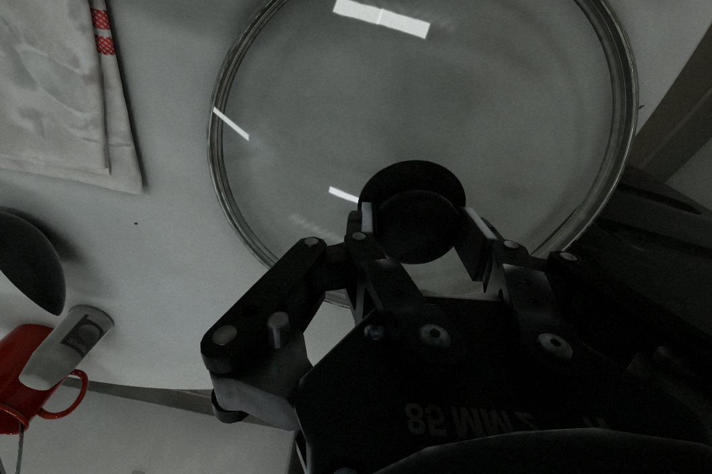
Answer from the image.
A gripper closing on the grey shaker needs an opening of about 0.04m.
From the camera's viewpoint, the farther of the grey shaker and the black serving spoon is the grey shaker.
